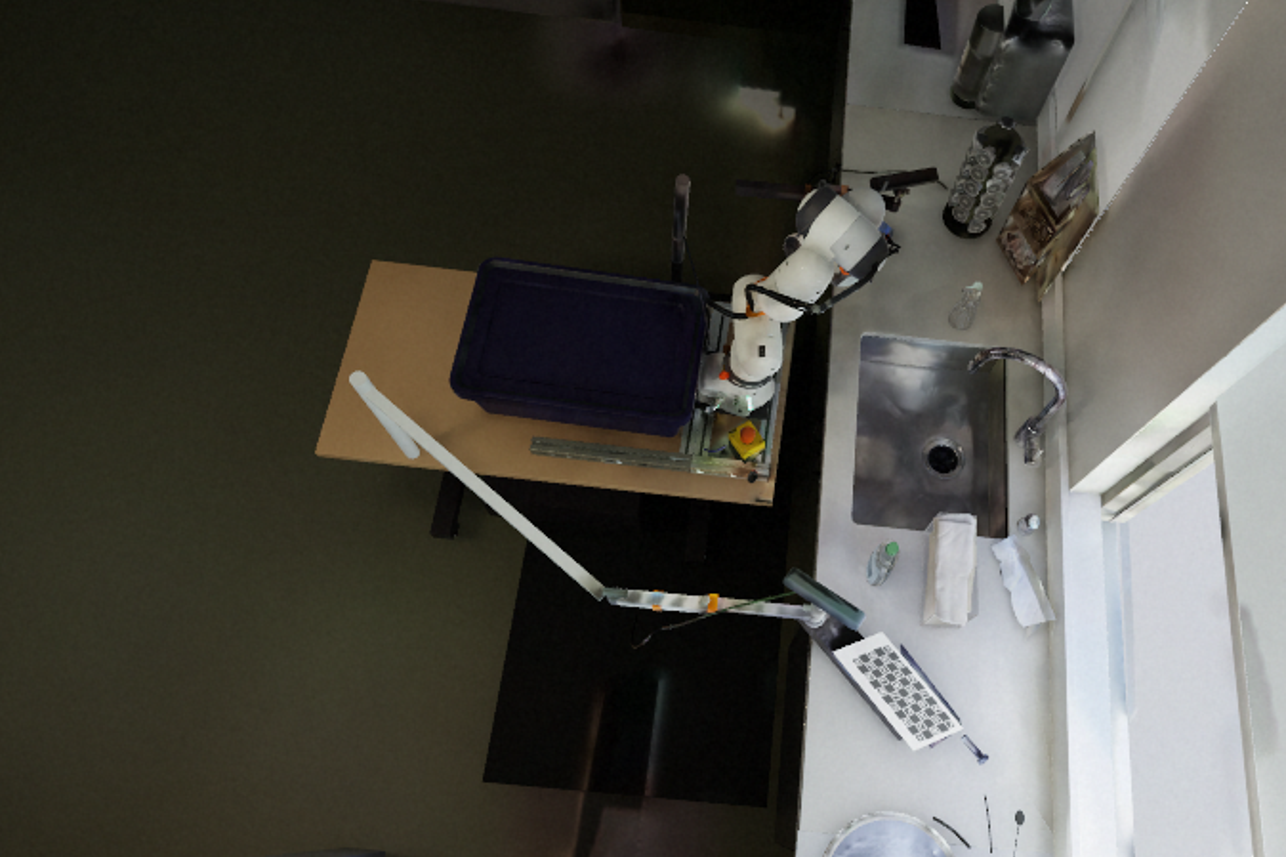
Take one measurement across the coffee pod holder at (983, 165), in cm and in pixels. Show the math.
Actual size ≈ 36.9 cm
Opposite edges: (955, 234), (1012, 118)
Size in pixels = sqrt((1012 - 955)^2 + (234 - 118)^2) = 129 px
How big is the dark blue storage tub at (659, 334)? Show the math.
Actual size ≈ 60.7 cm
Opposite edges: (463, 325), (702, 358)
Size in pixels = sqrt((702 - 463)^2 + (358 - 325)^2) = 241 px
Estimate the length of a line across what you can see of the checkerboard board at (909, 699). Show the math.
Actual size ≈ 29.2 cm
Opposite edges: (860, 639), (942, 740)
Size in pixels = sqrt((942 - 860)^2 + (740 - 639)^2) = 130 px
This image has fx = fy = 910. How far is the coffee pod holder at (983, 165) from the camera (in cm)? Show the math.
Distance from the camera = focal length * actual size / size in pixels = 910 * 36.9 / 129 = 260.3 cm
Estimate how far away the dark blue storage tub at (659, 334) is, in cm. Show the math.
Distance from the camera = focal length * actual size / size in pixels = 910 * 60.7 / 241 = 229.2 cm
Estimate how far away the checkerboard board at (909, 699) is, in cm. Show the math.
Distance from the camera = focal length * actual size / size in pixels = 910 * 29.2 / 130 = 204.4 cm
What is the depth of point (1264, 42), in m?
1.608
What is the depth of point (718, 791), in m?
2.900
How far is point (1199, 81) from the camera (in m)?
1.840
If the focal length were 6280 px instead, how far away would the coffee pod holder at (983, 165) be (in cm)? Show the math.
Distance from the camera = focal length * actual size / size in pixels = 6280 * 36.9 / 129 = 1796.4 cm
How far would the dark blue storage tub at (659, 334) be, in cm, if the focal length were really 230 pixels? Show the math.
Distance from the camera = focal length * actual size / size in pixels = 230 * 60.7 / 241 = 57.9 cm
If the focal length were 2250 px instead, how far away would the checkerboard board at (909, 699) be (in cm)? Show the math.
Distance from the camera = focal length * actual size / size in pixels = 2250 * 29.2 / 130 = 505.4 cm
